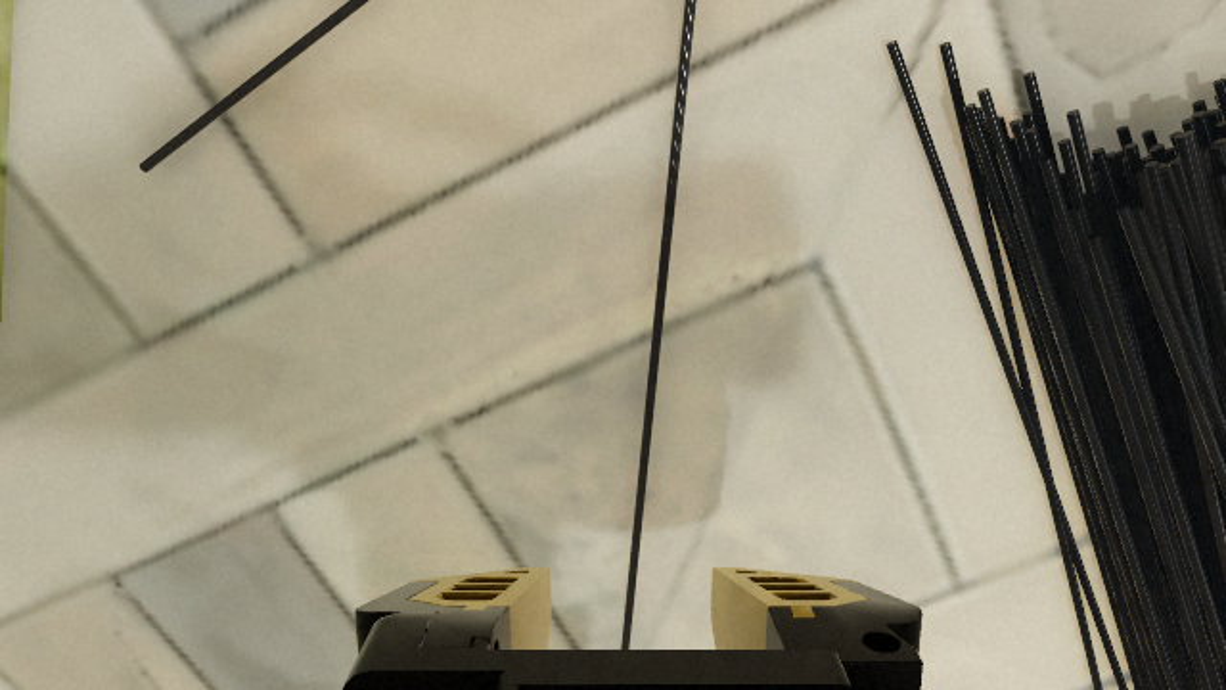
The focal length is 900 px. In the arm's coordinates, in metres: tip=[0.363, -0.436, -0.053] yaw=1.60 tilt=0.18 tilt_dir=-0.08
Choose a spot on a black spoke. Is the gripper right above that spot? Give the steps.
Black spoke: pixel (658, 321)
Going straight down, the gripper lands at: (631, 491)
Gap right in the image ≈ 0.007 m
Gap up in the image ≈ 0.053 m
Image right, in the arm's axes = (cos(yaw), sin(yaw)) = (cos(1.60), sin(1.60)) = (-0.029, 1.000)
Image up, in the arm's axes = (-sin(yaw), cos(yaw)) = (-1.000, -0.029)
Move = gap right × image right + gap up × image up = 0.007 × (-0.029, 1.000) + 0.053 × (-1.000, -0.029) = (-0.053, 0.005) m
Goal = tip + move = (0.363, -0.436) + (-0.053, 0.005) = (0.310, -0.431) m
Length of the move = √((-0.053)² + 0.005²) = 0.053 m
Lined up (within 0.02 m)? 0.053 ≥ 0.02, so no
